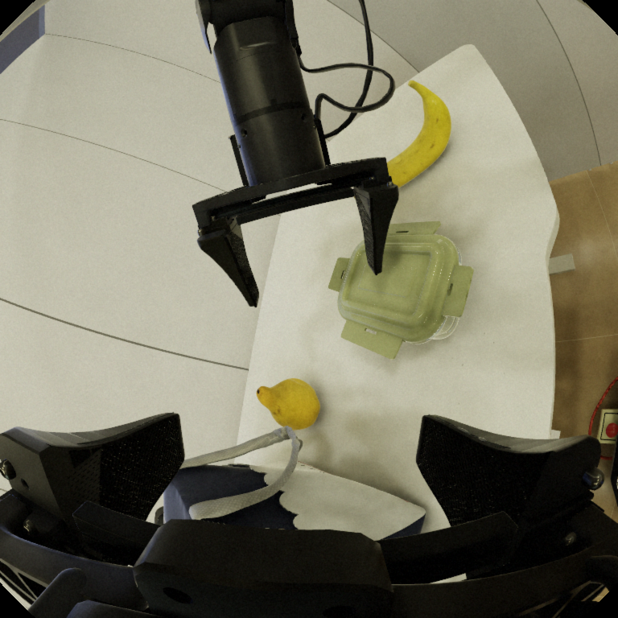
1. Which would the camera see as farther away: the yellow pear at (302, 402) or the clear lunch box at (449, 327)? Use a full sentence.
Between the yellow pear at (302, 402) and the clear lunch box at (449, 327), the more distant from the lens is the yellow pear.
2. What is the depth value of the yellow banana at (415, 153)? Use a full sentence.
From where the picture was taken, the yellow banana at (415, 153) is about 0.308 metres away.
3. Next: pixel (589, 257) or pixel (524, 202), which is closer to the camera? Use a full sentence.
In the comparison between pixel (589, 257) and pixel (524, 202), the closer to the camera is pixel (524, 202).
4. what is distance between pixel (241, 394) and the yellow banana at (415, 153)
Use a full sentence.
The distance of pixel (241, 394) from the yellow banana at (415, 153) is about 0.581 metres.
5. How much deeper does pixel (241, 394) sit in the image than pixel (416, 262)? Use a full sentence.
The depth gap between pixel (416, 262) and the farther pixel (241, 394) is 0.383 metres.
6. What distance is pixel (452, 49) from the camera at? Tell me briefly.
The distance from the camera to pixel (452, 49) is 0.440 metres.
